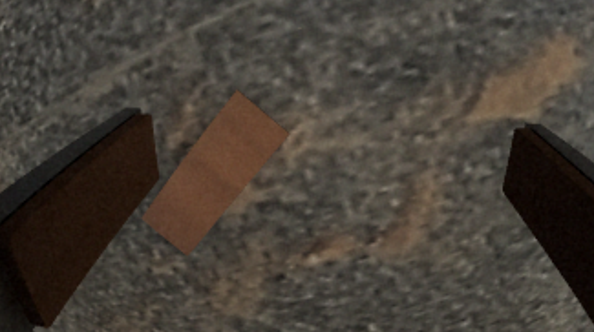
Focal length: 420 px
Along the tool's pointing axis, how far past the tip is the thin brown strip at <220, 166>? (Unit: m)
Around 0.094 m forward.
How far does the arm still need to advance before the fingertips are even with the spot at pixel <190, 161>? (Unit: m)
0.094 m forward.
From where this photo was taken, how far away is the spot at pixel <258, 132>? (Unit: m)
Maybe 0.183 m.
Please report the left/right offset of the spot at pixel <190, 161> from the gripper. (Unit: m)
I'd say 0.067 m to the left.
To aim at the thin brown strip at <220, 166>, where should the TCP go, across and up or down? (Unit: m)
Slide 0.053 m to the left and 0.047 m down.
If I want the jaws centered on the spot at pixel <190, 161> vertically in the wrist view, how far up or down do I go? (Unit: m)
That's 0.044 m down, gripper frame.
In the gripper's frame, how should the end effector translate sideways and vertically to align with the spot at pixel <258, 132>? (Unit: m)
The alignment correction needed for the spot at pixel <258, 132> in gripper coordinates is 0.034 m to the left and 0.031 m down.
